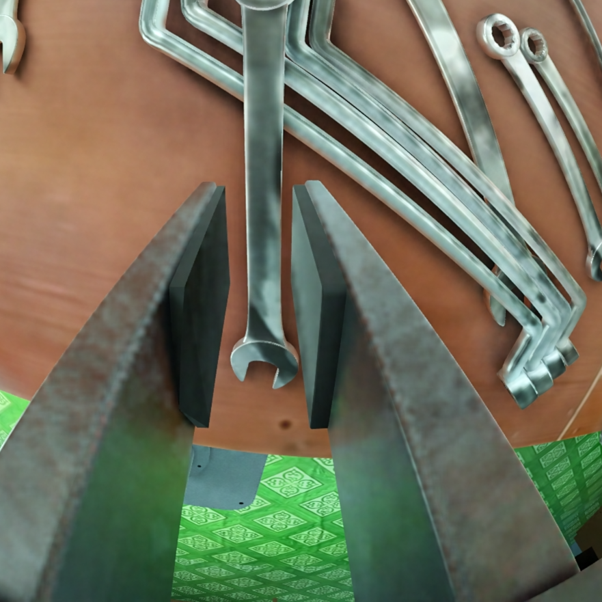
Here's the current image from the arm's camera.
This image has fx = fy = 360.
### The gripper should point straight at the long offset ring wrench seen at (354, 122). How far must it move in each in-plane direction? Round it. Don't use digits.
Three centimetres to the right and three centimetres up

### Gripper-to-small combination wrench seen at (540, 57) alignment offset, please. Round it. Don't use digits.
Eleven centimetres to the right and six centimetres up

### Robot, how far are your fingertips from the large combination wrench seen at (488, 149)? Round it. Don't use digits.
Nine centimetres

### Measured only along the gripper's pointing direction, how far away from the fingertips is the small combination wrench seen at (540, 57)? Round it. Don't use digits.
Three centimetres

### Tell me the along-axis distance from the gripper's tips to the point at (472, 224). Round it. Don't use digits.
One centimetre

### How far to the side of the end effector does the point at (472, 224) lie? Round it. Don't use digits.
Seven centimetres to the right

